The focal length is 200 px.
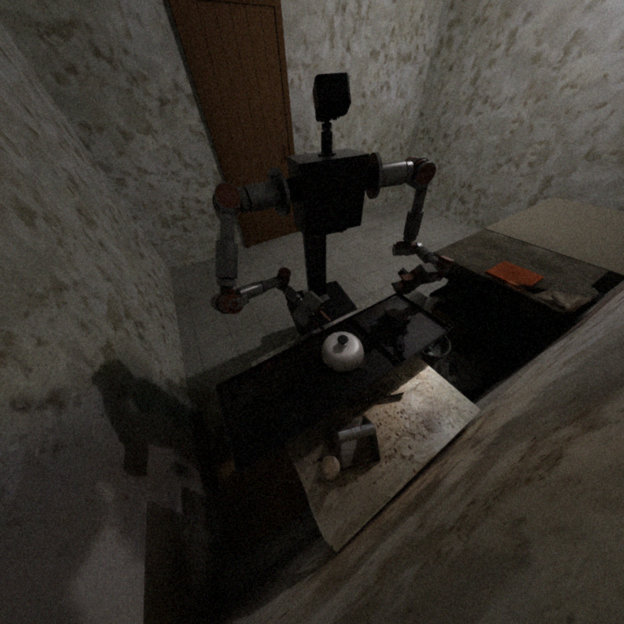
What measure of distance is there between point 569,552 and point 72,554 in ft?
3.075

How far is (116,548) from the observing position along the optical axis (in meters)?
0.579

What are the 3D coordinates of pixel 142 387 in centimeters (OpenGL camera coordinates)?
(-86.5, -38.4, -101.4)

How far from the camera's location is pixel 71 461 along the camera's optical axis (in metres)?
0.570

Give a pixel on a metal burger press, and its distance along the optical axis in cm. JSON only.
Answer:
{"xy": [354, 447], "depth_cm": 61.0}

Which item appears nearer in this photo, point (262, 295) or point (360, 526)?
point (360, 526)

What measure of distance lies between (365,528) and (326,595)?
9.27 inches

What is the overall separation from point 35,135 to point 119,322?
115.4cm

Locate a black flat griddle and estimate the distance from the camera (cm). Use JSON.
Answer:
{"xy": [265, 396], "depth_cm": 66.6}

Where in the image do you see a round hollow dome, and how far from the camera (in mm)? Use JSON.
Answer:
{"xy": [344, 356], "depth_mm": 692}

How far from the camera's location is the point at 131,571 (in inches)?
23.15

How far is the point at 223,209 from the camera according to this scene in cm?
67.1

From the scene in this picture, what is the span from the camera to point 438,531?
0.226 metres

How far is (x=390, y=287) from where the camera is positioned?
2.224 m

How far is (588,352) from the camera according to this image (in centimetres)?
40.9

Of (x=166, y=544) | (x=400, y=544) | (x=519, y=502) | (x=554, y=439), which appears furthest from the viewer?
(x=166, y=544)

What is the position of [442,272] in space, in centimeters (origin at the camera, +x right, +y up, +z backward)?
(56.0, 16.9, -85.4)

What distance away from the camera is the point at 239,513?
104.7cm

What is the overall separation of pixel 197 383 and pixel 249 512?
0.917 meters

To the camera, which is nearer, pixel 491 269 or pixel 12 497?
pixel 12 497

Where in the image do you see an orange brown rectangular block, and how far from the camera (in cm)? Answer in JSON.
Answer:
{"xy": [516, 278], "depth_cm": 104.6}
